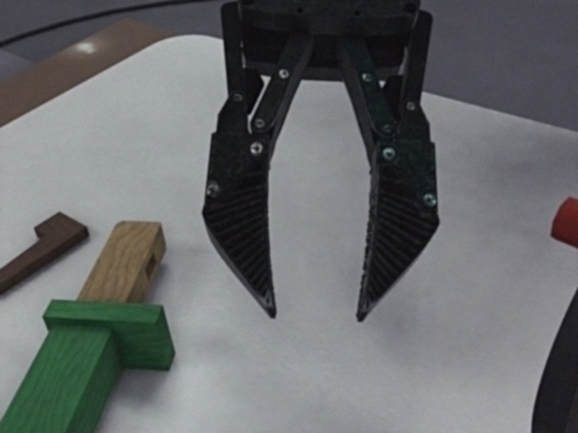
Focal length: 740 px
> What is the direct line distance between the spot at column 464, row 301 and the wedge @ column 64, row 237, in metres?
Just about 0.23 m.
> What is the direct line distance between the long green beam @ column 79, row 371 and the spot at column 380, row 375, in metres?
Just about 0.14 m.
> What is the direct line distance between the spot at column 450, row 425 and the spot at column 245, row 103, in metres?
Just about 0.16 m.
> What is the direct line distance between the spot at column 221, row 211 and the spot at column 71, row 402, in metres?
Just about 0.10 m.
